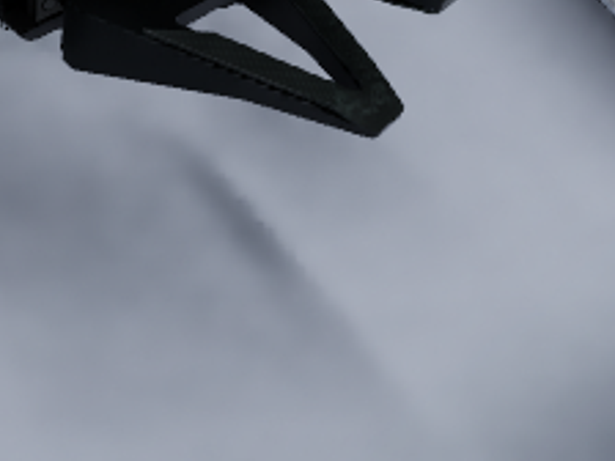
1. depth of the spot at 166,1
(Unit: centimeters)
23.1 cm
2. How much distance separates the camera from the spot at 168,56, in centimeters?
22.3 cm
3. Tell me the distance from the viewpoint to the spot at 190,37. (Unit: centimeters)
22.2 cm
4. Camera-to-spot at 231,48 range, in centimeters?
22.3 cm
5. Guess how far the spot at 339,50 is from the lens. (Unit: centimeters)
23.3 cm
